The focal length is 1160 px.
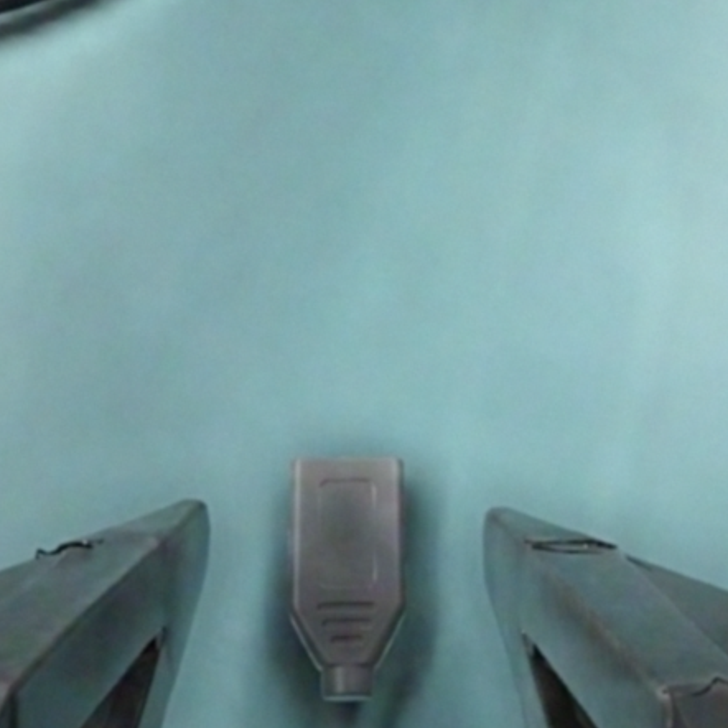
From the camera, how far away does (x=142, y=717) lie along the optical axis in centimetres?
13.5

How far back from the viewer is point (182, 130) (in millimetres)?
212

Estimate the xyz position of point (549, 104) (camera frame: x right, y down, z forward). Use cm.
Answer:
(3.5, -4.8, 21.4)

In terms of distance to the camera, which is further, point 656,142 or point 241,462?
point 656,142

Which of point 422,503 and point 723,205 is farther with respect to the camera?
point 723,205

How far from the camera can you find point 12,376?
7.63 inches

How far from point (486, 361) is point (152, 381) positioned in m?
0.06

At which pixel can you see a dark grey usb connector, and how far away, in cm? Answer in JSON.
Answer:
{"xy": [330, 546], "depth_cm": 17.3}

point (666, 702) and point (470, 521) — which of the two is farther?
point (470, 521)

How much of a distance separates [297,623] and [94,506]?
3.9 cm

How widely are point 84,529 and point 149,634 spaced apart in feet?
0.17

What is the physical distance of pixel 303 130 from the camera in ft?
0.69

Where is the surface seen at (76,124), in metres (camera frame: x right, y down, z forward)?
(-0.052, -0.044, 0.212)

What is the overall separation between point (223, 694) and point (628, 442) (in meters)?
0.07

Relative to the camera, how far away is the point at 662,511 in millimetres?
186

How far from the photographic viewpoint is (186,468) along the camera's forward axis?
7.41 inches

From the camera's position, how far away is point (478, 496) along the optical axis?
0.612 feet

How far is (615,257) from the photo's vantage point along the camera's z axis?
0.20 meters
